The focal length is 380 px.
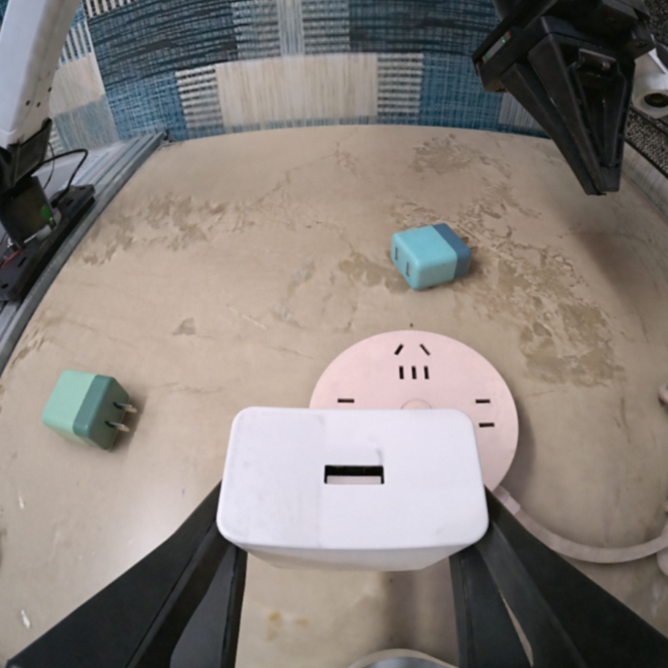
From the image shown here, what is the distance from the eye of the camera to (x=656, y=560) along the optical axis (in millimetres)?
126

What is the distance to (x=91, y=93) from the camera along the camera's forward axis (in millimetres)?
474

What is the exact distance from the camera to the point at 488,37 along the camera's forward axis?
0.506 feet

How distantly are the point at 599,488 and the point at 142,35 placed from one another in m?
0.757

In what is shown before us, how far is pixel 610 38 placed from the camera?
0.370 feet

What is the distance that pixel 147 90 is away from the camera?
1.604 ft

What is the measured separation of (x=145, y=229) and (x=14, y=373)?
18.8 cm

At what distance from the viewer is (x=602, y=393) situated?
19.7 cm

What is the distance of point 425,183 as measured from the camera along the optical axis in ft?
1.175

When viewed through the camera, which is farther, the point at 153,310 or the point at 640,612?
the point at 153,310

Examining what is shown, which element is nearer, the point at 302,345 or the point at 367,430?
the point at 367,430

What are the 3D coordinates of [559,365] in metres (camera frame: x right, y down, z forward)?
(0.145, 0.020, 0.213)

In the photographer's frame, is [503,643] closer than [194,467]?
Yes

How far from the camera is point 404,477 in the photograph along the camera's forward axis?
71mm

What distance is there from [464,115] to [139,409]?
2.002 ft

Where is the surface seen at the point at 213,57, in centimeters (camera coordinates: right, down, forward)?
(-18.9, -42.8, 45.7)

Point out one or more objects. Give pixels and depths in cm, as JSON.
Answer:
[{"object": "power strip cord", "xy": [626, 552], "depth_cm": 12.0}, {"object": "green plug", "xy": [90, 413], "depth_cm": 17.9}, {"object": "blue plug", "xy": [431, 259], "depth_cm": 24.2}, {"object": "white plug", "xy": [378, 509], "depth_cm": 6.7}]

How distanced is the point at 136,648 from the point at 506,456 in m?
0.157
